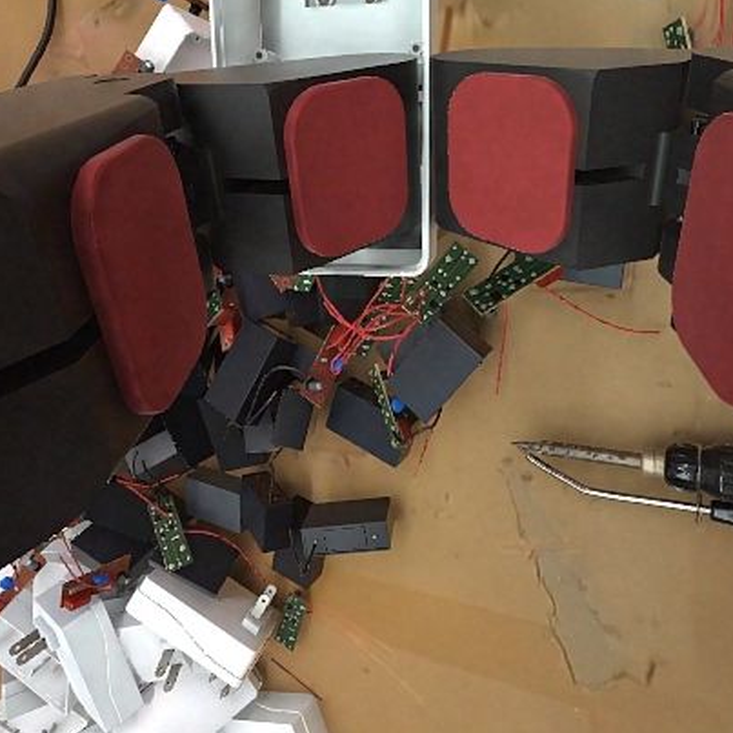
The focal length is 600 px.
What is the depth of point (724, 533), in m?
0.272
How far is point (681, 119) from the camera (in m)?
0.111
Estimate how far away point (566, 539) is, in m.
0.306
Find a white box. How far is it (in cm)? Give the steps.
Location: (100, 650)
Opposite edges: (39, 615), (143, 698)
Apparent size = √((143 − 39)² + (698 − 615)²) = 133 px
Real size ≈ 8.6 cm
Depth = focal length × real size ÷ apparent size = 600 × 8.6 ÷ 133 = 38.8 cm
